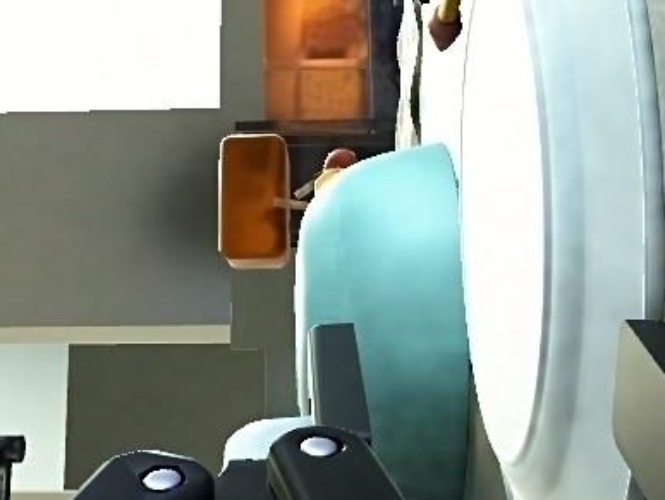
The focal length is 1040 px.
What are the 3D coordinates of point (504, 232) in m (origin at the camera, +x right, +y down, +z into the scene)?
(0.041, -0.004, 0.251)

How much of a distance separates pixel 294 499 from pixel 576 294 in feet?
0.321

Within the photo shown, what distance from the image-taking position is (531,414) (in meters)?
0.222

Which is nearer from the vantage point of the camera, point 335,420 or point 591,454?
point 335,420

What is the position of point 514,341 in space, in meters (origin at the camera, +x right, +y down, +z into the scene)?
(0.041, 0.021, 0.242)

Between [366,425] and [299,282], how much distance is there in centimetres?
31.3

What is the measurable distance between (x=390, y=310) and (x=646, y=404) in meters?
0.255

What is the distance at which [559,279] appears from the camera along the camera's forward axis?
20.0 cm

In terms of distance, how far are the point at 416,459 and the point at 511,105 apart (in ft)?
0.721

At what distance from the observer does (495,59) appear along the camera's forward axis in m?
0.256

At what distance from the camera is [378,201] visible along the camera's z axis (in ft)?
1.424

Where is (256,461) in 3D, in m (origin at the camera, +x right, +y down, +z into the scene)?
(-0.010, 0.026, 0.132)

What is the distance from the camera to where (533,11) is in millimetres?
212

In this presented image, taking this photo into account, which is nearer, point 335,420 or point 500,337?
point 335,420

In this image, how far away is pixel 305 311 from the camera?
1.432 ft

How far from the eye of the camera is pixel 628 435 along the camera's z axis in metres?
0.167

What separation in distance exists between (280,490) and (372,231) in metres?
0.310

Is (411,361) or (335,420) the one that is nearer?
(335,420)

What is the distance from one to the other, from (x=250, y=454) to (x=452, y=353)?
278mm

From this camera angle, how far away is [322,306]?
42.6cm

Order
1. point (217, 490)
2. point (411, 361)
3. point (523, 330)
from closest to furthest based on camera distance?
point (217, 490)
point (523, 330)
point (411, 361)

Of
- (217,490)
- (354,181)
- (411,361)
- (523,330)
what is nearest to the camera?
(217,490)

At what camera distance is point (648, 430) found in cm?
15.7
